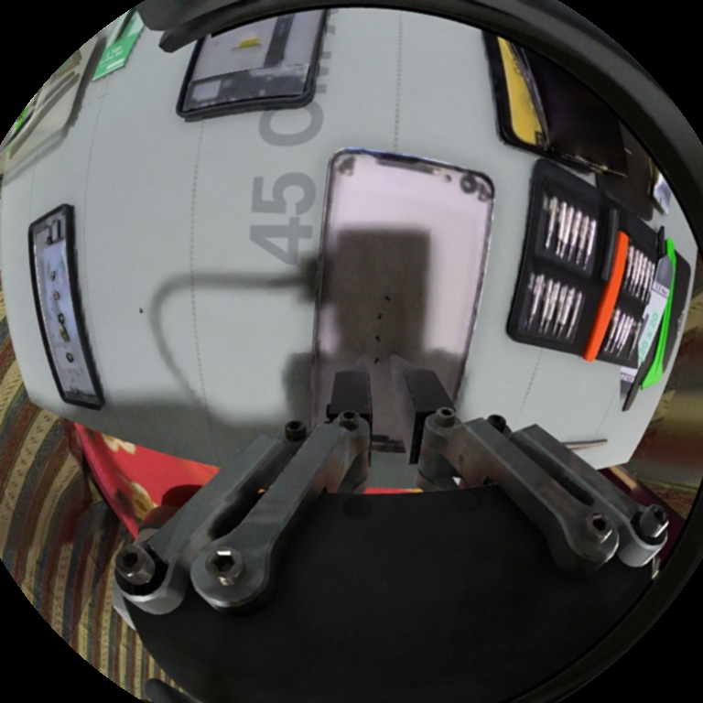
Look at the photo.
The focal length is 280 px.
Guess how far the orange pry bar @ (600, 331) is from the lens. (in m)
Relative to the camera, the orange pry bar @ (600, 331) sits at a depth of 0.122 metres.
Estimate the extra distance from the camera to the black screwdriver bit case @ (551, 287) compared with the surface at (284, 98). (in m)
Along the optical axis, the black screwdriver bit case @ (551, 287) is offset behind the surface at (284, 98) by 0.028 metres.
Between the surface at (483, 71) and the flat pry blade @ (661, 281), how much farther out is the latter? (in m)
The distance from the camera to the flat pry blade @ (661, 281) exceeds that to the surface at (483, 71) by 0.023 metres.
Need depth of the surface at (360, 168) from the camera. (in m)
The z-distance from the camera to the surface at (360, 168) is 0.106 metres.
What is the true 3D distance from the surface at (135, 147) to the surface at (441, 351)? (in m)
Going straight from the surface at (135, 147) to the surface at (441, 351) covers 0.211 metres.
Give me the range from the camera to the surface at (648, 373). (in m)
The estimated depth of the surface at (648, 373) from the camera is 0.132 metres.
Looking at this photo, what's the depth of the surface at (135, 147)? (in m)
The depth of the surface at (135, 147) is 0.097 metres.
Where along the depth axis is the surface at (265, 103), counting from the camera? (in m)
The surface at (265, 103) lies at roughly 0.090 metres from the camera.
